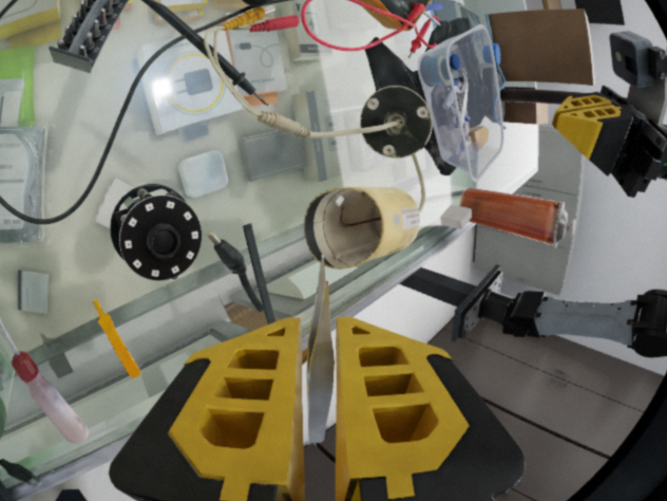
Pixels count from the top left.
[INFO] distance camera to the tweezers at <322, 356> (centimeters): 8
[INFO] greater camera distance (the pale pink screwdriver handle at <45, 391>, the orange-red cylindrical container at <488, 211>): orange-red cylindrical container
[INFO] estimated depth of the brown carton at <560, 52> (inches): 14
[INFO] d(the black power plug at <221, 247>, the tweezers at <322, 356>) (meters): 0.16
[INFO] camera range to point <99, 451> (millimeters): 181
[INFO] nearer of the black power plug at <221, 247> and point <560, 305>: black power plug at <221, 247>
